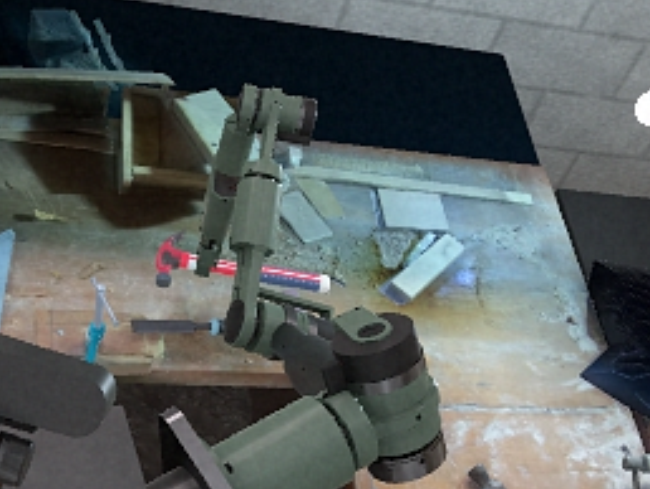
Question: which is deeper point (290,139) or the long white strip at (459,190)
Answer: the long white strip at (459,190)

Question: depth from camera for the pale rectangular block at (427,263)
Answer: 2.00 m

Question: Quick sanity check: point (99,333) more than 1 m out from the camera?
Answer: yes

